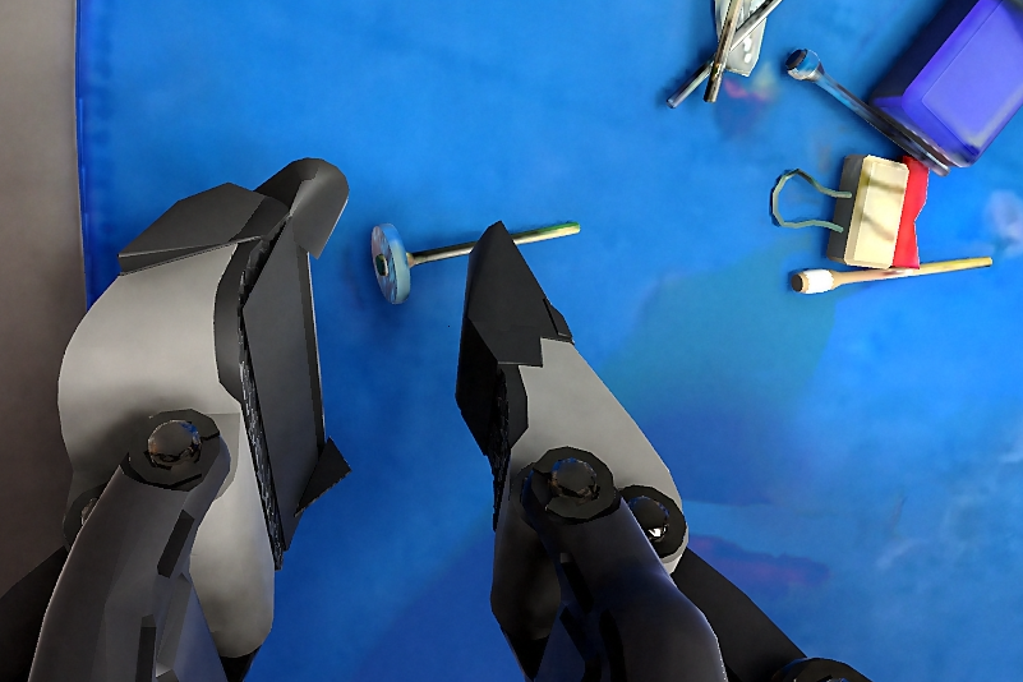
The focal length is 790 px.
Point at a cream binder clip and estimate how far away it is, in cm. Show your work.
Pixel: (860, 212)
Endpoints: (772, 200), (917, 214)
Size in pixels = √((917 − 772)² + (214 − 200)²) = 146 px
Real size ≈ 3.1 cm
Depth = focal length × real size / size in pixels = 790 × 3.1 / 146 = 16.8 cm
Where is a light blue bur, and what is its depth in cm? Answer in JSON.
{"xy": [390, 257], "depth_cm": 13.7}
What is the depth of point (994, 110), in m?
0.149
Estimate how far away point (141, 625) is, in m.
0.067
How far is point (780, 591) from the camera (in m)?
0.180
